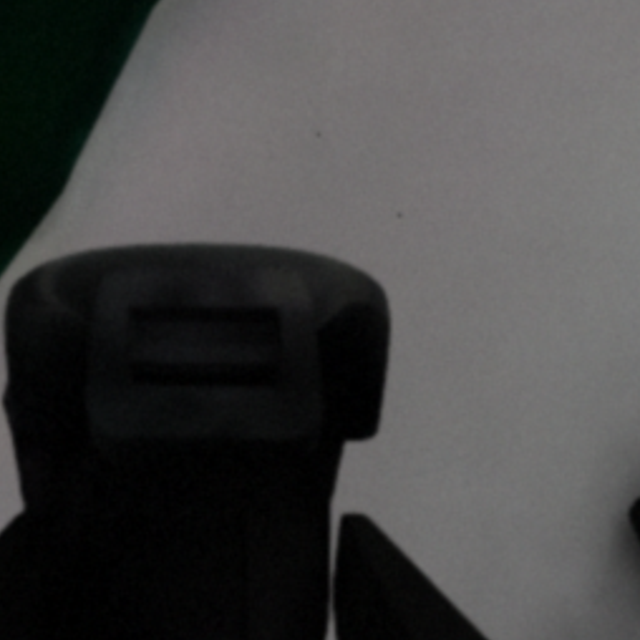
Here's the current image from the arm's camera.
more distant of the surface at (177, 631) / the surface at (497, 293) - The surface at (497, 293).
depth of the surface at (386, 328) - 84 mm.
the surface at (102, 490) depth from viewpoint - 106 mm.
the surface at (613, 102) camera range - 245 mm.
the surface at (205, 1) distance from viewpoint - 234 mm.
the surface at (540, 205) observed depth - 237 mm.
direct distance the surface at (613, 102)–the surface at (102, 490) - 191 mm.
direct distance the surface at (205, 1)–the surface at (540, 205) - 105 mm.
